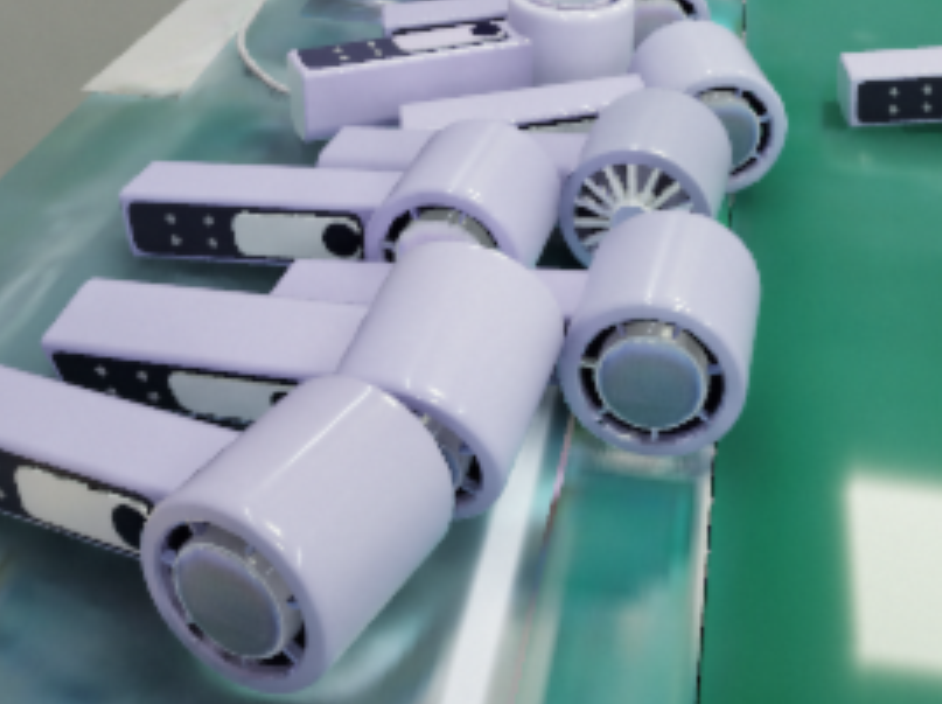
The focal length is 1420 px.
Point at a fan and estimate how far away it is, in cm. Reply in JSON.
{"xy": [656, 309], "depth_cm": 41.0}
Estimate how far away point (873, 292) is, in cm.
53.5
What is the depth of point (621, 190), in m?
0.504
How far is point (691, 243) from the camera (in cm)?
44.1
